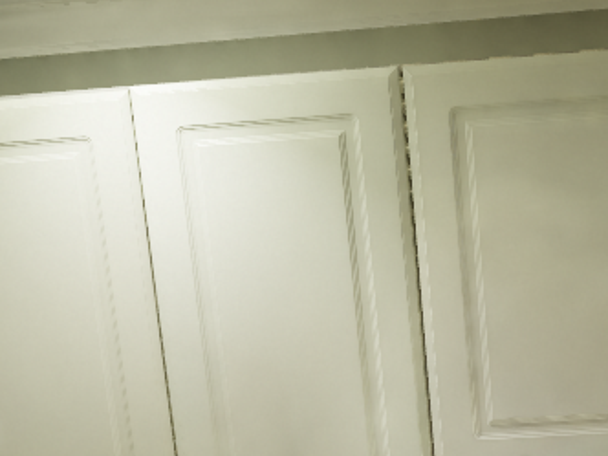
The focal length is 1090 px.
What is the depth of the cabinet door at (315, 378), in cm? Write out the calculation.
True size ≈ 37.4 cm
Edges: (170, 391), (424, 369)
Apparent size = √((424 - 170)² + (391 - 369)²) = 255 px
Depth = focal length × true size / apparent size = 1090 × 37.4 / 255 = 159.9 cm
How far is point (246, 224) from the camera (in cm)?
153.5
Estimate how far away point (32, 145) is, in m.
1.537
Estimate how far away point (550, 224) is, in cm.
151.4
